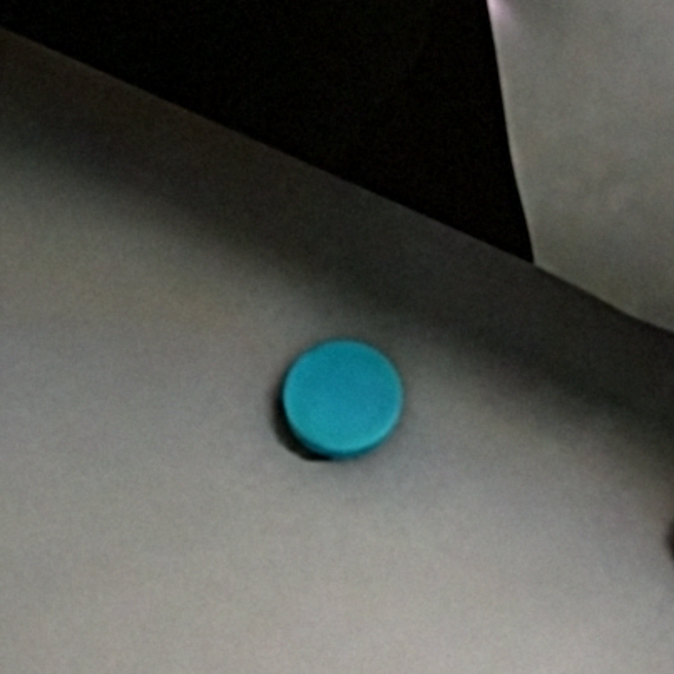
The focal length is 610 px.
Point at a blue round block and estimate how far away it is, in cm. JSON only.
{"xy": [328, 418], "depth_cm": 27.5}
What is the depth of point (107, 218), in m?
0.330
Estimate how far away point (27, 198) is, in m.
0.333
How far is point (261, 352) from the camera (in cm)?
30.2
